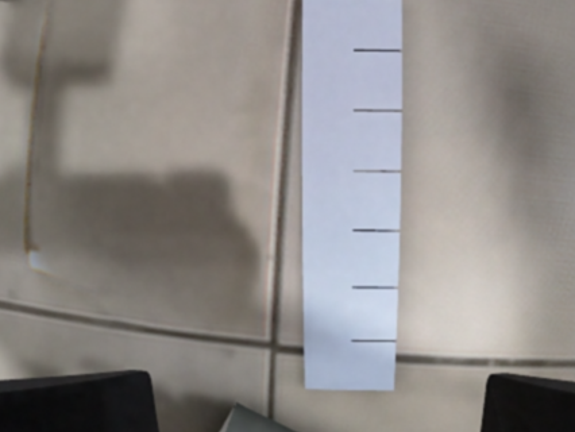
Q: What distance is the point at 104,367 from the camera at in centimeters? Just the number.
A: 20.4
Q: What distance separates the point at 161,334 from the camera in centimeters? Just the number.
A: 19.9
Q: How far off is the point at 506,254 from whoever took this picture in centimeters? Just the number.
A: 18.0
Q: Compute the depth of the point at 413,290 in camera coordinates. Give it in centimeters. Just the number.
A: 18.6
Q: Let me know the depth of the point at 15,409. Give it in centimeters. Just the number.
A: 3.9
Q: Work out how far the point at 439,407 is from the camera's viewpoint. Give it in centimeters. Just the number.
A: 19.2
Q: How far is the point at 437,276 located from the point at 104,367 in centimeters? Just the number.
A: 13.7
